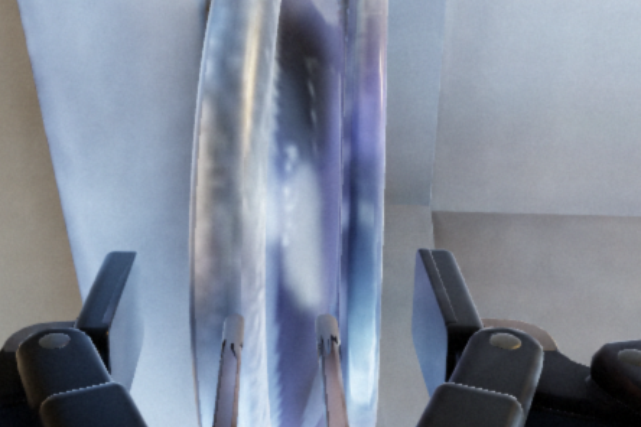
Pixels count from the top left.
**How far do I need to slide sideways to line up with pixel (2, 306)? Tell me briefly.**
Roughly 11.8 cm left for pixel (2, 306).

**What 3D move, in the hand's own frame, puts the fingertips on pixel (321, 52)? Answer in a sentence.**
Shift 0.9 cm right, 4.6 cm up and 1.9 cm forward.

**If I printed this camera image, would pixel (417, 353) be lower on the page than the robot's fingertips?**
Yes.

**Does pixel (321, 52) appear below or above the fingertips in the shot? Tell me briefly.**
In the shot, pixel (321, 52) is above the fingertips.

